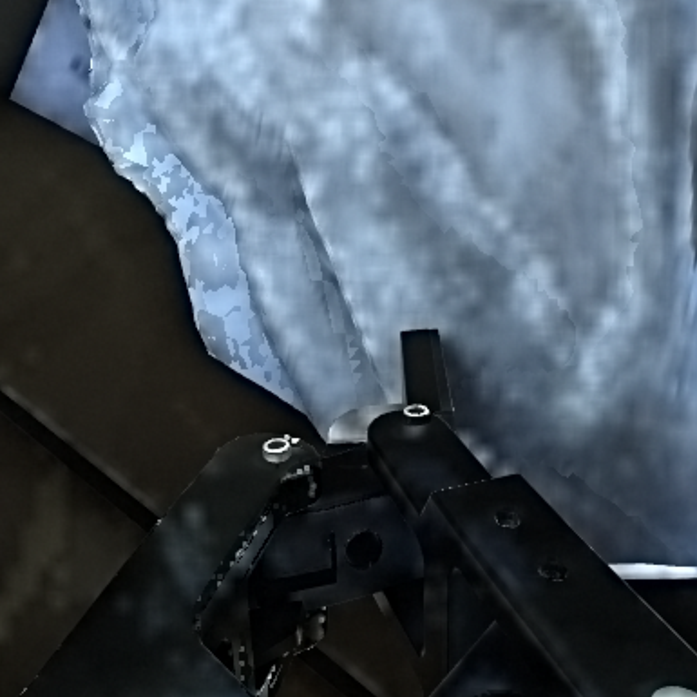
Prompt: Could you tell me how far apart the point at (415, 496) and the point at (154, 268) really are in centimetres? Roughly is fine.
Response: I'd say 14cm.

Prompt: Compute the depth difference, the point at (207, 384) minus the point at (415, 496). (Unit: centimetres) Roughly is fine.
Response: 10cm farther.

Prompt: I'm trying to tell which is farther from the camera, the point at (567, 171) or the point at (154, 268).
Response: My answer is the point at (154, 268).

